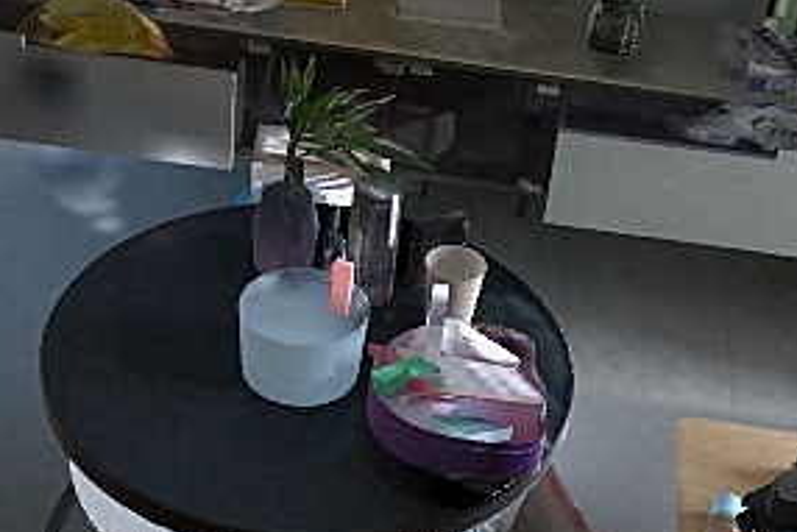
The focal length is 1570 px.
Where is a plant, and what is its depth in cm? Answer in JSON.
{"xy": [296, 238], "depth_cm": 223.8}
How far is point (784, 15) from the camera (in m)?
3.068
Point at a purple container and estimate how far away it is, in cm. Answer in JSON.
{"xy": [477, 369], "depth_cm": 206.7}
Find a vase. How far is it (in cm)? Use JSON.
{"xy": [625, 26], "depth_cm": 292.7}
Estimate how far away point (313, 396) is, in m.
2.053
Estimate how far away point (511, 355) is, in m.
2.086
